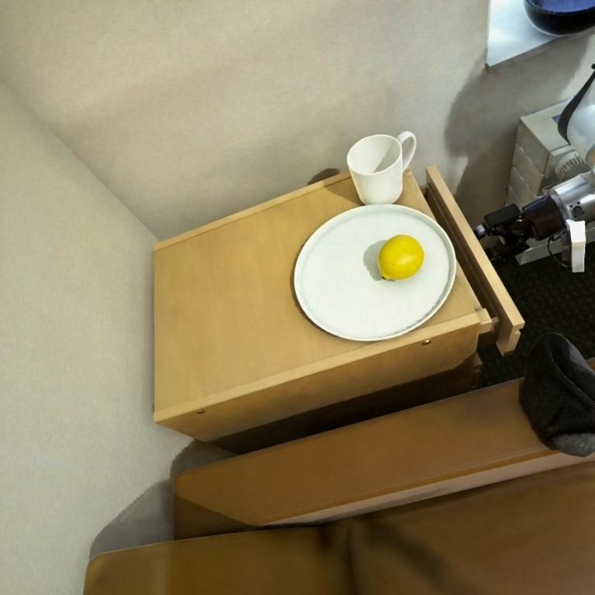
The depth of the white mug at (383,157) is 74.0 centimetres.
Seen from the camera, the lemon at (407,258) lies at a depth of 61.8 centimetres.
How much farther point (579,346) is than point (83,376) from the camera: 57.8 centimetres.
Point (510,61) lies at roughly 78.7 centimetres from the camera.
The segment joining the white mug at (383,157) and point (541,248) has a length of 68.3 centimetres.
